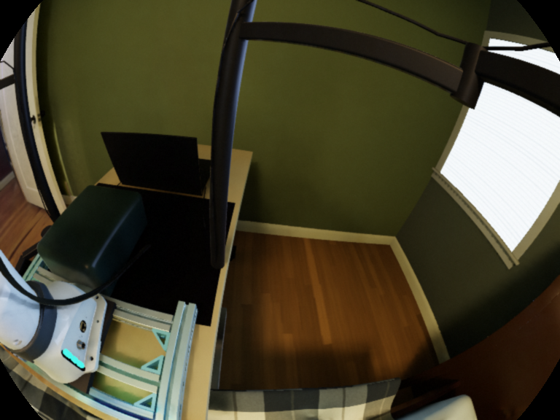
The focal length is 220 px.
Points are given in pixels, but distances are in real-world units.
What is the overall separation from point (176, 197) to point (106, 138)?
1.038ft

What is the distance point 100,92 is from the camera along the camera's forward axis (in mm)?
900

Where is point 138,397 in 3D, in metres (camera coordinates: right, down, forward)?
(-0.256, 0.341, 0.230)

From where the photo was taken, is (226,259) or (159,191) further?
(159,191)

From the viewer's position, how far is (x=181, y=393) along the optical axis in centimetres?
25.9

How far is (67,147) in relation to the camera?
1065 millimetres

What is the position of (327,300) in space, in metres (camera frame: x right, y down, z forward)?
(0.309, 0.582, 1.307)

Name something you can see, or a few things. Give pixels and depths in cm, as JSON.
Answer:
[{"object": "laptop", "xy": [144, 162], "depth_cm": 59.1}, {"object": "dark rounded box", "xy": [92, 219], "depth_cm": 37.5}]

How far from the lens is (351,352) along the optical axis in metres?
1.03

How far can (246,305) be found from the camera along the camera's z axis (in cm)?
117.8

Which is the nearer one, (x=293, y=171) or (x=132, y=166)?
(x=132, y=166)

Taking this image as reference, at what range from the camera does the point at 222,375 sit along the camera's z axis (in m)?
0.83

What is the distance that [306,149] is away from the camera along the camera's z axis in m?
1.28

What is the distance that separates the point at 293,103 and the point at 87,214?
107.6 cm

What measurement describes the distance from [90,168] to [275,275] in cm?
161.8

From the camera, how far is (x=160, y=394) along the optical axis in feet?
0.76

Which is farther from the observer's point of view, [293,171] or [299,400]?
[293,171]

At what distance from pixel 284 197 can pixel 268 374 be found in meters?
1.10
